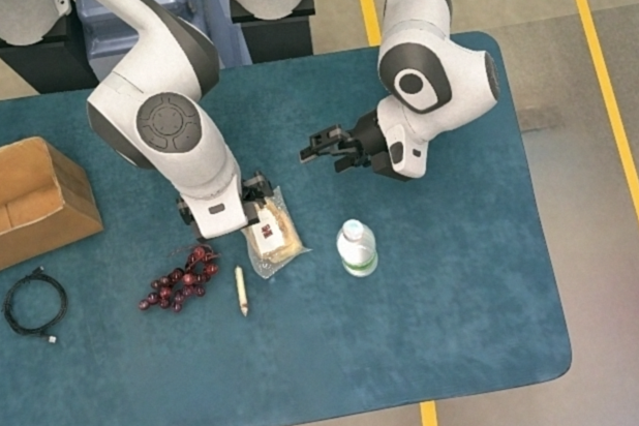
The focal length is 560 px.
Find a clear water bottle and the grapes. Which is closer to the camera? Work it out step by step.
Clear water bottle: pixel (357, 253), depth ~ 87.2 cm
Grapes: pixel (208, 272), depth ~ 100.6 cm
Comparison: 87.2 < 100.6
Answer: clear water bottle
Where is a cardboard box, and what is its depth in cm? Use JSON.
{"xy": [41, 185], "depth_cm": 106.0}
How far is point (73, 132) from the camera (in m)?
1.09
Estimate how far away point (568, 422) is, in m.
1.72
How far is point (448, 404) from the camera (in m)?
1.73
